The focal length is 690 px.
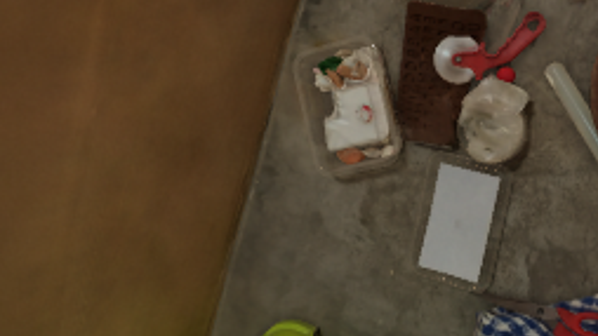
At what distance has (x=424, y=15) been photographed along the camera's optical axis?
958 millimetres

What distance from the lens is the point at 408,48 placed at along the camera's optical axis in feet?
3.269

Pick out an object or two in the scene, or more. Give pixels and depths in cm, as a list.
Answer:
- white paper card (460, 193): 99.2 cm
- red pizza cutter (469, 62): 95.1 cm
- brown silicone alphabet mold (439, 109): 97.4 cm

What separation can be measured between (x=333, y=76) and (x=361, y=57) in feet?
0.173

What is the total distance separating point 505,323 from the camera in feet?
3.069

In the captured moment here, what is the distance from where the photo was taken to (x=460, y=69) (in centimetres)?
96.1

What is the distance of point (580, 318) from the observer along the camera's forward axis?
92.9 centimetres

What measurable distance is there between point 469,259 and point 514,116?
230 mm

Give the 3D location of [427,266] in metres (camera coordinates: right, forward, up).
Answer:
(0.194, 1.026, -0.147)

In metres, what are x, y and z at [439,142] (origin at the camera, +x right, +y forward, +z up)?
(0.202, 0.970, 0.037)

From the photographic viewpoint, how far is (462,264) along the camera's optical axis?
1.004 meters

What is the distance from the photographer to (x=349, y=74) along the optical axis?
101.8 cm

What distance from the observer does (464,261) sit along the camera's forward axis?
1002 mm
